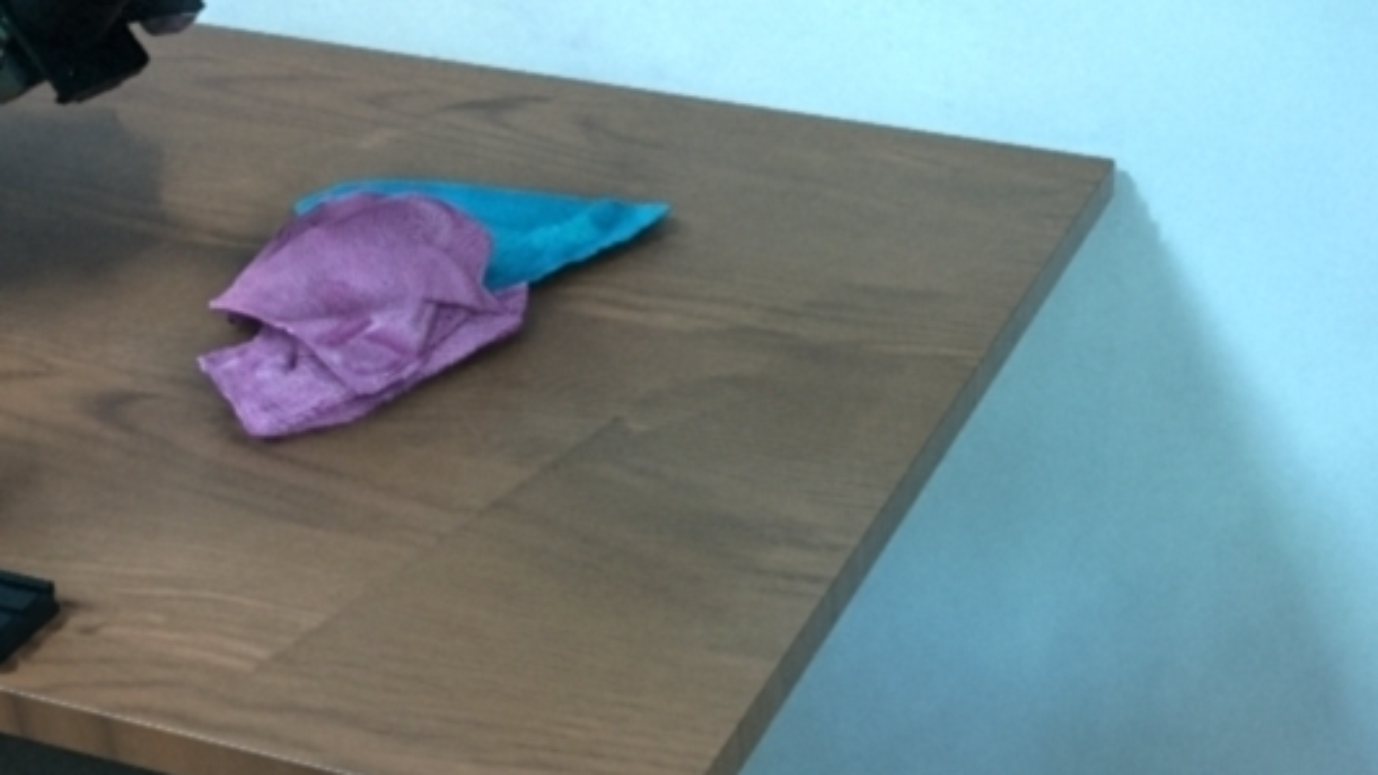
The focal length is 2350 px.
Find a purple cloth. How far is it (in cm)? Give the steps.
Pixel: (418, 281)
Edges: (218, 388), (491, 237)
Span in pixels = √((491 − 218)² + (388 − 237)²) = 312 px
True span ≈ 19.6 cm
Distance from the camera = focal length × true span / span in pixels = 2350 × 19.6 / 312 = 147.6 cm
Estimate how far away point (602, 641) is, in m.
1.209
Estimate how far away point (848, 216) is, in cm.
162.6
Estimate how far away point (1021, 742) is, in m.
2.036
